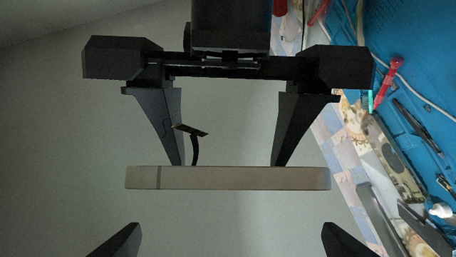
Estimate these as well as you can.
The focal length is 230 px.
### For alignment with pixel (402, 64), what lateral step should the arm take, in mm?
230 mm to the right or so.

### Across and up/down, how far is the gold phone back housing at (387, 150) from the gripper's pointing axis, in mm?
It's 269 mm to the right and 121 mm down in the gripper's frame.

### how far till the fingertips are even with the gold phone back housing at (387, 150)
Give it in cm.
Around 25.6 cm to go.

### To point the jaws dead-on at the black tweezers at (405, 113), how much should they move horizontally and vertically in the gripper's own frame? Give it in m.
The alignment correction needed for the black tweezers at (405, 113) in the gripper's frame is 0.252 m to the right and 0.040 m down.

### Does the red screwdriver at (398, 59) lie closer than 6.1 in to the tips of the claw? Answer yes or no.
No.

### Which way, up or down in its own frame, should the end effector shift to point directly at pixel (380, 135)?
To aim directly at pixel (380, 135), the end effector must shift, in its own frame, down.

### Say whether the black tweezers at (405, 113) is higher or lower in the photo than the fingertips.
The black tweezers at (405, 113) is higher in the photo.

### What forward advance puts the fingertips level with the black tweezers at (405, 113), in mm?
229 mm forward.

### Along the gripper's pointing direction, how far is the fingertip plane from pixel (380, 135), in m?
Close to 0.269 m.

